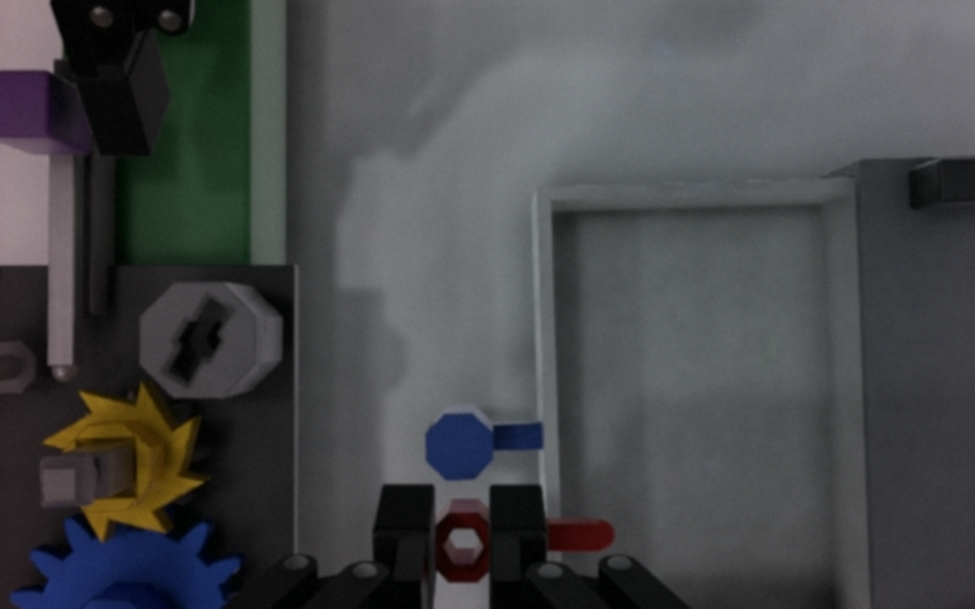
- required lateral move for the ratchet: left
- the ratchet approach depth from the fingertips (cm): 1.5
